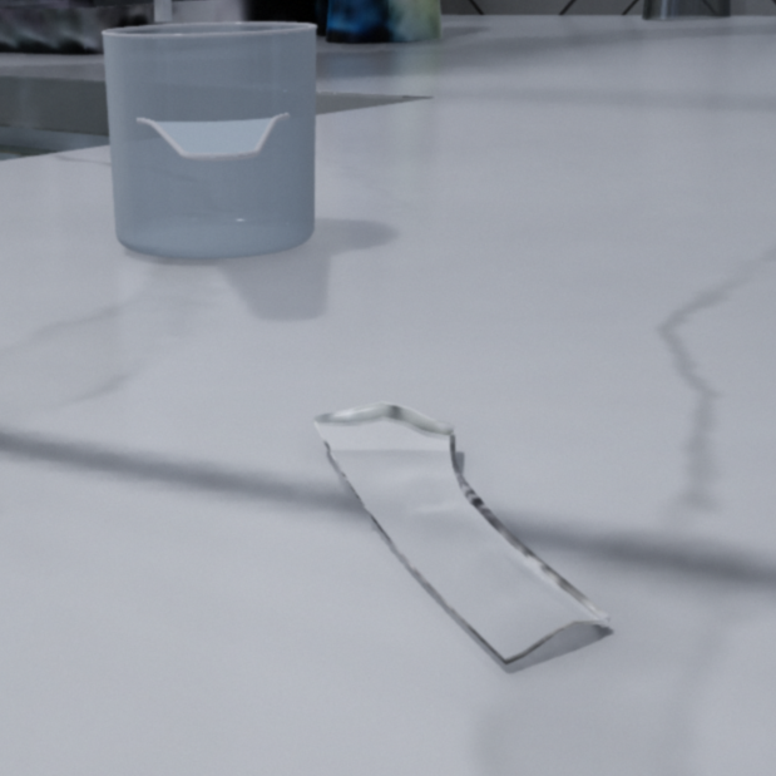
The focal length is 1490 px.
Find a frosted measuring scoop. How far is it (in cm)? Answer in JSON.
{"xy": [204, 148], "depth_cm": 26.9}
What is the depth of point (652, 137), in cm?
49.9
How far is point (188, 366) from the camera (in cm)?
24.3
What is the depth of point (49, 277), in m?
0.315
